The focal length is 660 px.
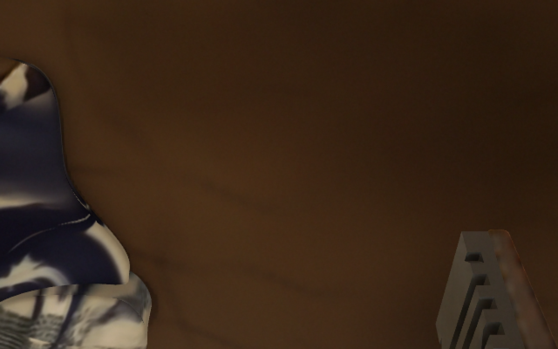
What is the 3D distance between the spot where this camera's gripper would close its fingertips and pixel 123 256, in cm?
22.6

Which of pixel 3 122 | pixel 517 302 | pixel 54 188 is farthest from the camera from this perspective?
pixel 54 188

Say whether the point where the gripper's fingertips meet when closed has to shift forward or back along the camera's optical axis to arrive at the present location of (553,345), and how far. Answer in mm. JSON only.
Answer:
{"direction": "back", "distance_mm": 22}

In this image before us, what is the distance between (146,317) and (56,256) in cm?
6.3

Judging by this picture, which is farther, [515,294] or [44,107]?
[44,107]

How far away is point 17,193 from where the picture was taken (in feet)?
0.89

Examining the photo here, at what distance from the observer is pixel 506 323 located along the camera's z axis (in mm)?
86

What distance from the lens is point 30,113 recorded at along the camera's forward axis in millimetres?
253

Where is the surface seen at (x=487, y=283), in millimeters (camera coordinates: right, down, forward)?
(29, 15, 92)

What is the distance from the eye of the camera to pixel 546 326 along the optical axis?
86 mm

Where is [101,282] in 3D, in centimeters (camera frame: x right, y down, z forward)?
(-8.7, 5.3, 32.2)

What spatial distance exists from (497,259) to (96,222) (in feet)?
0.79

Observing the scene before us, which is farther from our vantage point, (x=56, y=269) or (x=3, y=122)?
(x=56, y=269)

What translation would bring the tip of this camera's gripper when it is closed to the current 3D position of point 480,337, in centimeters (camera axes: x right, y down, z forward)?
(3.9, 0.5, -1.8)

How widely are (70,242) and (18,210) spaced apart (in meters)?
0.03

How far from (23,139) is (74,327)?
0.332ft

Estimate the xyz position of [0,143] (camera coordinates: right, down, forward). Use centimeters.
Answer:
(-10.9, -1.2, 25.7)

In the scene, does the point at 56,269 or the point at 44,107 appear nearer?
the point at 44,107

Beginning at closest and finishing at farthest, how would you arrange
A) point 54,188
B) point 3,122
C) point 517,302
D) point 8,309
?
point 517,302
point 3,122
point 54,188
point 8,309

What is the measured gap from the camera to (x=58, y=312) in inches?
12.05

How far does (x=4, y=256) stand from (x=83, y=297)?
0.04m

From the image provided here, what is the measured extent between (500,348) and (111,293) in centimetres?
26.2

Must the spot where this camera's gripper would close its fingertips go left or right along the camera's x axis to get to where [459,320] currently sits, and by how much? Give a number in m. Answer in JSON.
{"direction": "right", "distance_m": 0.039}

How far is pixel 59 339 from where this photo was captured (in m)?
0.31

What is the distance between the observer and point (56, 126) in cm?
26.4

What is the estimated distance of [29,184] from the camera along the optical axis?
0.896 ft

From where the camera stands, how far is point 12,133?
25.6 cm
